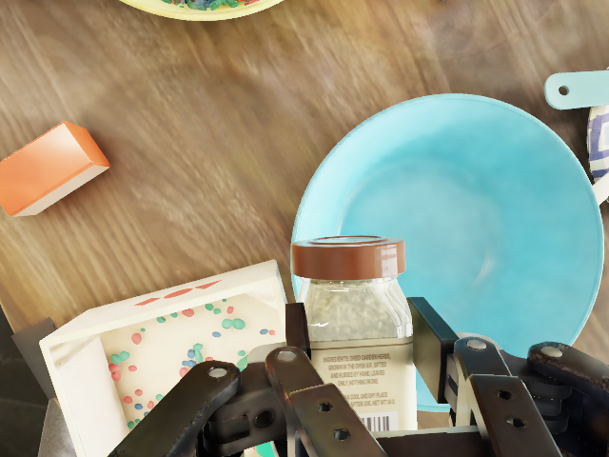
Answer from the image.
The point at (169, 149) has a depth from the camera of 11.6 inches.
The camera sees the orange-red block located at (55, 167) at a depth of 10.3 inches.
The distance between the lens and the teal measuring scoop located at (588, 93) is 10.6 inches.
